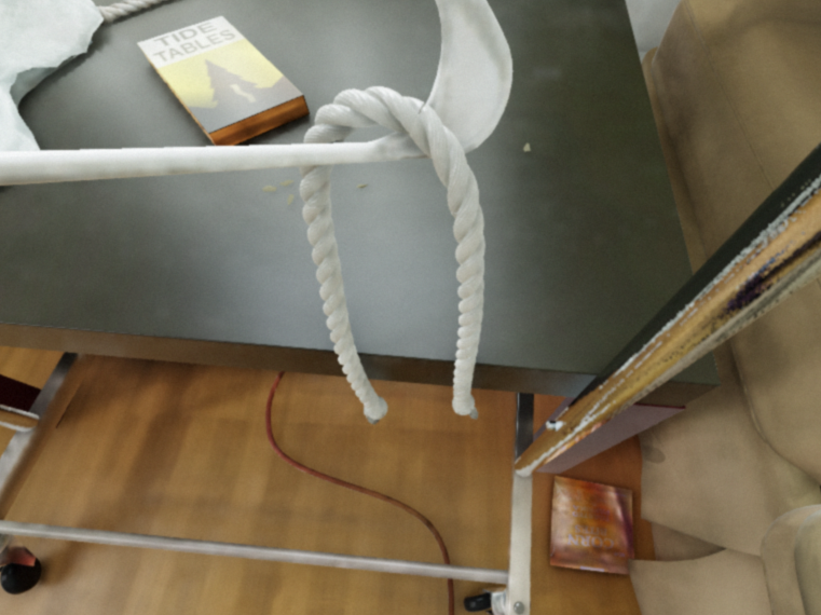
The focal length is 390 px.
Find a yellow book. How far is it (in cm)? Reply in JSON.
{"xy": [224, 84], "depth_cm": 36.3}
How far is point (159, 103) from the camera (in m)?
0.379
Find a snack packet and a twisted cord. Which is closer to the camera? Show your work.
Snack packet: at (606, 514), depth ~ 59.8 cm
Twisted cord: at (418, 114), depth ~ 12.9 cm
Depths: 12.9 < 59.8
Closer: twisted cord
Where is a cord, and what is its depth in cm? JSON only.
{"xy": [125, 9], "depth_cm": 44.7}
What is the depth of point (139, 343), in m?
0.277
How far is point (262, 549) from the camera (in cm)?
49.6
